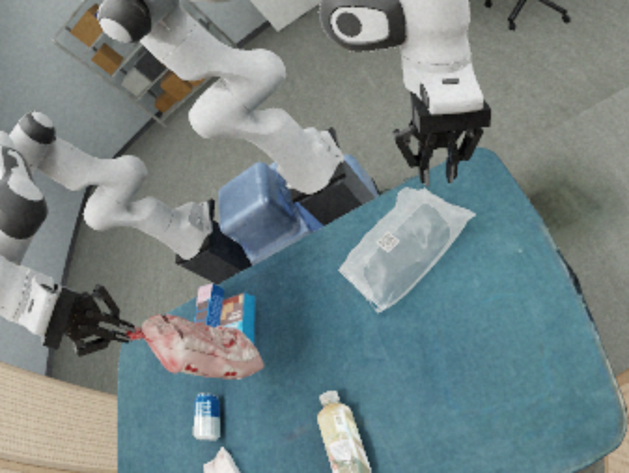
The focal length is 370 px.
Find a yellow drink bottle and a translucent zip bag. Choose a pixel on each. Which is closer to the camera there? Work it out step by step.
Yellow drink bottle: pixel (344, 470), depth ≈ 57.9 cm
Translucent zip bag: pixel (404, 234), depth ≈ 69.8 cm
Compare the depths: 57.9 < 69.8
Answer: yellow drink bottle
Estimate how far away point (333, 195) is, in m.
1.002
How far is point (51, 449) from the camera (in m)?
1.123
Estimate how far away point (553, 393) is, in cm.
47.3
